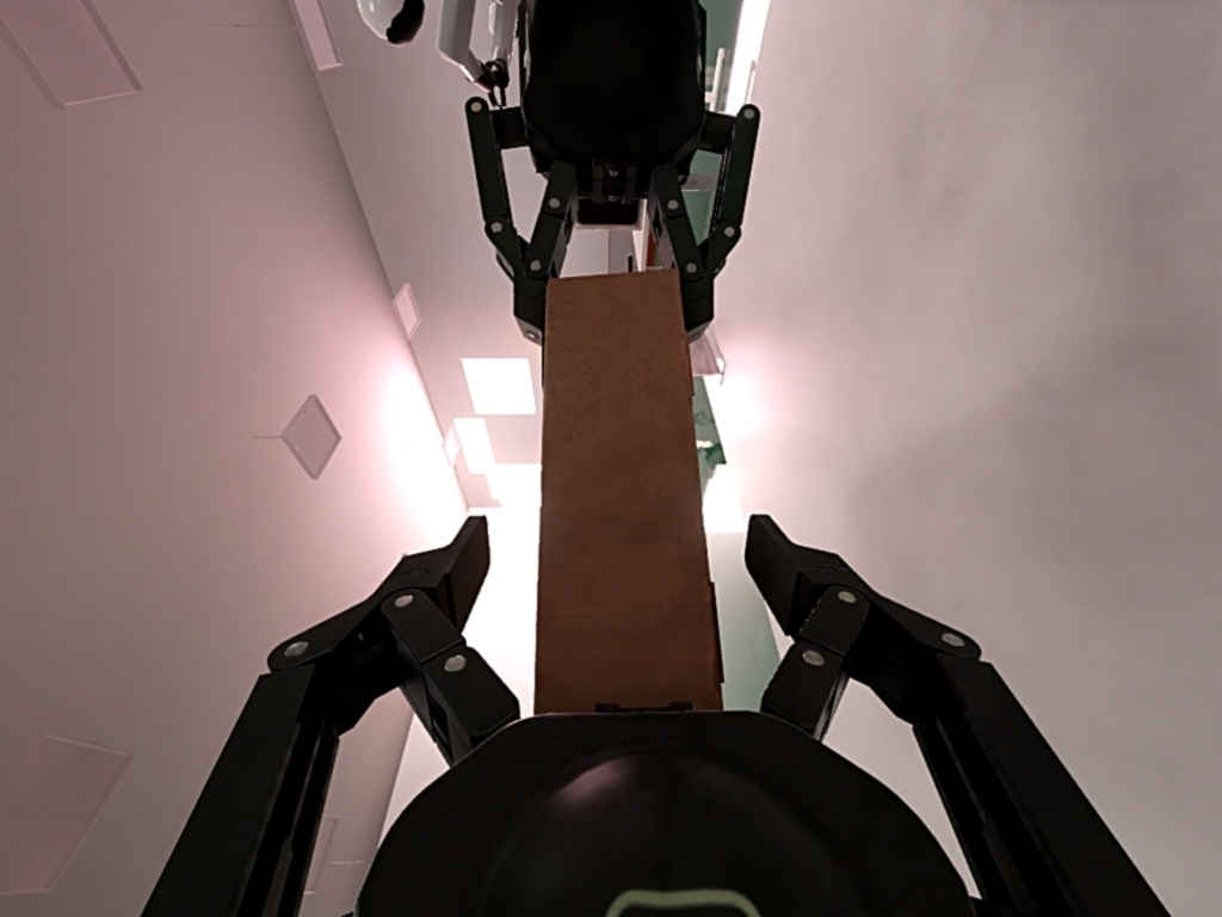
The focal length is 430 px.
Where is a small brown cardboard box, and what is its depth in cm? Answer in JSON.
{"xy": [641, 598], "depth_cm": 12.5}
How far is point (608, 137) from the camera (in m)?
0.17
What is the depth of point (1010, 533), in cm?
23.9
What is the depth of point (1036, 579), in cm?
22.5
